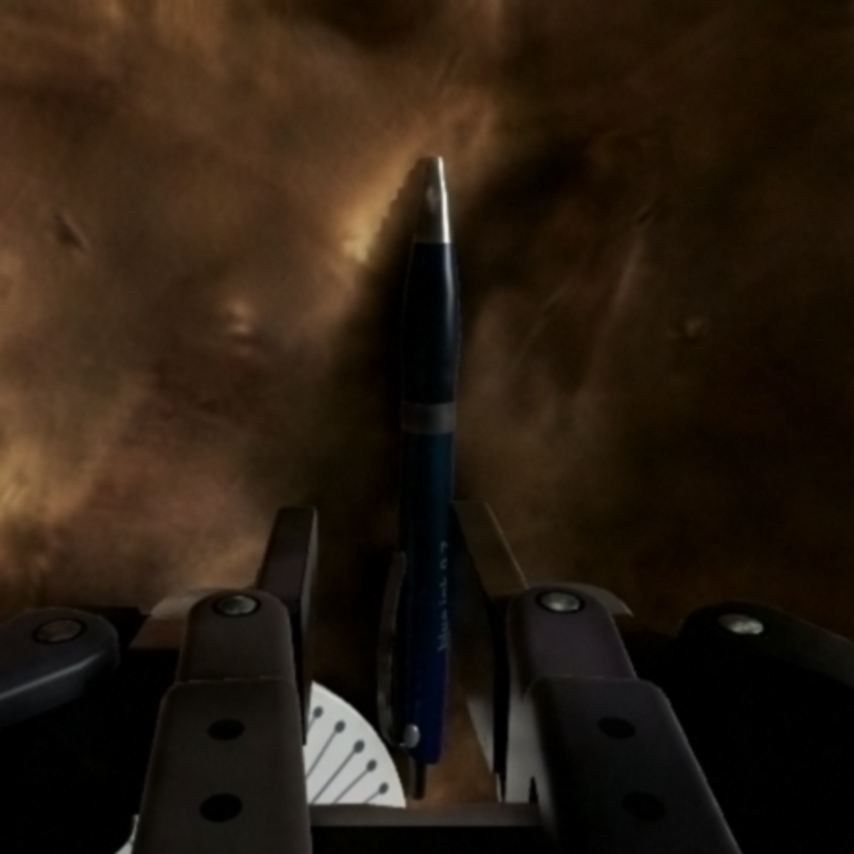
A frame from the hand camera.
Query: Please estimate how far the blue pen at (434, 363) lies ahead of the gripper tips along its pointing axis.
(A) 16.9 centimeters
(B) 2.2 centimeters
(C) 8.6 centimeters
(D) 4.3 centimeters
Result: B
Query: Are my fingertips within 18 centimeters of the point at (696, 283)?
(A) Yes
(B) No
Result: A
Query: Check the wrist cam and decide if the hand goes up or down to aim at the blue pen.
(A) up
(B) down
Result: A
Query: The blue pen sideways from the fingers: how far?
Result: Right 1.1 centimeters.
Query: lateral offset of the point at (56, 382) from the end effector's fingertips.
(A) right 5.5 centimeters
(B) left 5.5 centimeters
Result: B
Query: Tell me the end-effector-frame translation to the point at (748, 387).
(A) right 7.1 centimeters; down 2.6 centimeters; forward 2.3 centimeters
(B) left 7.1 centimeters; up 2.6 centimeters; forward 2.3 centimeters
(C) right 7.1 centimeters; up 2.6 centimeters; forward 2.3 centimeters
(D) left 7.1 centimeters; down 2.6 centimeters; forward 2.3 centimeters
Result: C
Query: What's the forward offset of the point at (56, 382) from the fingertips along the tool axis?
Result: 0.6 centimeters.
